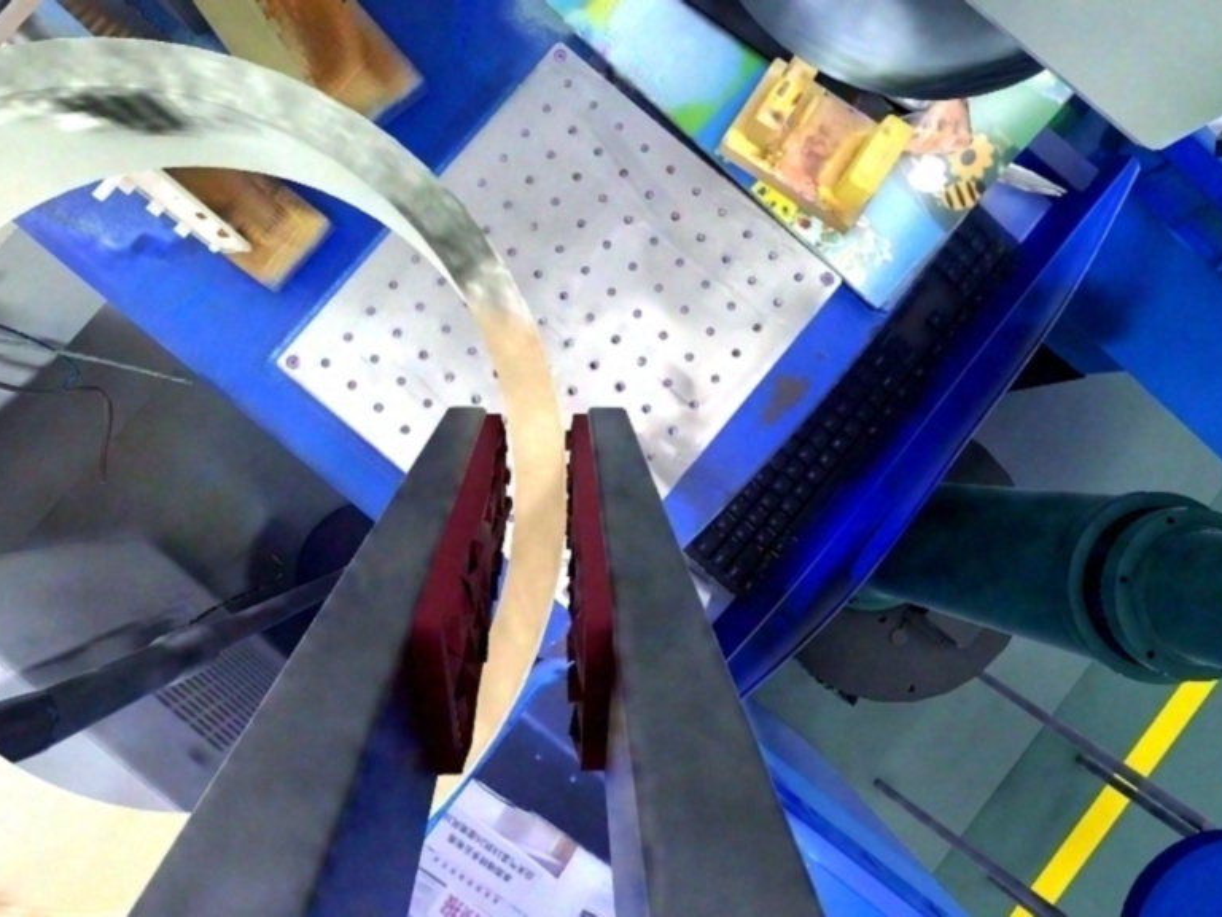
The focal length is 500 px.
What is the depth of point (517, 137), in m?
0.359
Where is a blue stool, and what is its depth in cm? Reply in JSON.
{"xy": [1202, 887], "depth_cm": 65.3}
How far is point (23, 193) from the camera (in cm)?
7.4
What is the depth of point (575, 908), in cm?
68.6
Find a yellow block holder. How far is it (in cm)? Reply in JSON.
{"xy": [821, 134], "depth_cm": 35.3}
